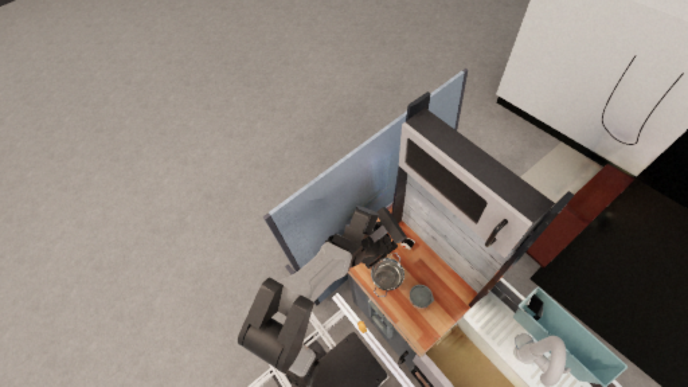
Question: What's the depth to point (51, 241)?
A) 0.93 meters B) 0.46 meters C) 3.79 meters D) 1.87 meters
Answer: D) 1.87 meters

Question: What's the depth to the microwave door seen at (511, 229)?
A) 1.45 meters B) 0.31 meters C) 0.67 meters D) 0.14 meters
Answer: C) 0.67 meters

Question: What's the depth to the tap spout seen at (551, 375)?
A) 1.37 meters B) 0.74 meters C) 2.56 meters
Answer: B) 0.74 meters

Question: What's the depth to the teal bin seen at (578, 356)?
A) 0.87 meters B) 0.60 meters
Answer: A) 0.87 meters

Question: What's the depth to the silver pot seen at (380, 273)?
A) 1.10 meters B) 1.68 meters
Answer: A) 1.10 meters

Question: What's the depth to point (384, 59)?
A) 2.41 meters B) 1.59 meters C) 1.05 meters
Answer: A) 2.41 meters

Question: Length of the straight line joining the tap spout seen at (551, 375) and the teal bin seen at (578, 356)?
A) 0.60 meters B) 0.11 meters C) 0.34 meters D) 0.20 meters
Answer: D) 0.20 meters

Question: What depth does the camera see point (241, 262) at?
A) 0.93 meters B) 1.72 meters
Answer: B) 1.72 meters

